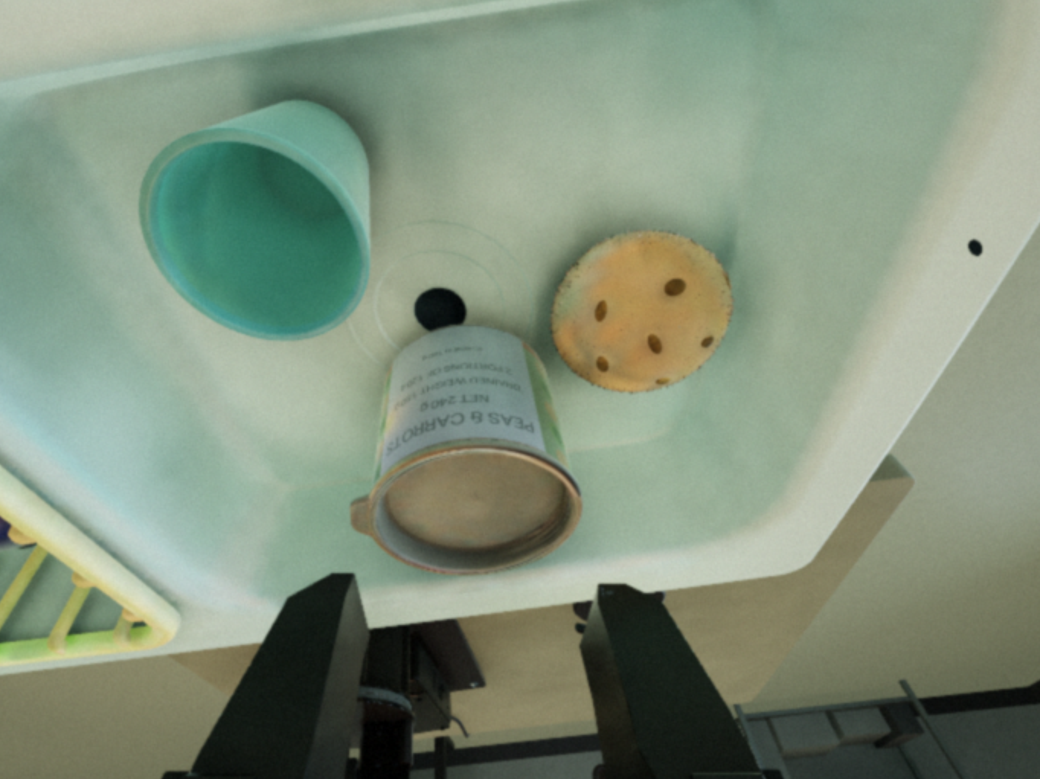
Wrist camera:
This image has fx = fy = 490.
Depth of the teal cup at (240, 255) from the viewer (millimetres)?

Roughly 118mm.

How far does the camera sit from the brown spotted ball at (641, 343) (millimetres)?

It's 142mm away.

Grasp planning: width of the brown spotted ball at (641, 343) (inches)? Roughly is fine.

2in, roughly.

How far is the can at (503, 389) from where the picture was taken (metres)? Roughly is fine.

It's 0.15m away.

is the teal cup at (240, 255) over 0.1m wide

no

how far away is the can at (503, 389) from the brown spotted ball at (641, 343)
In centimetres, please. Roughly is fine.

My estimate is 4cm.

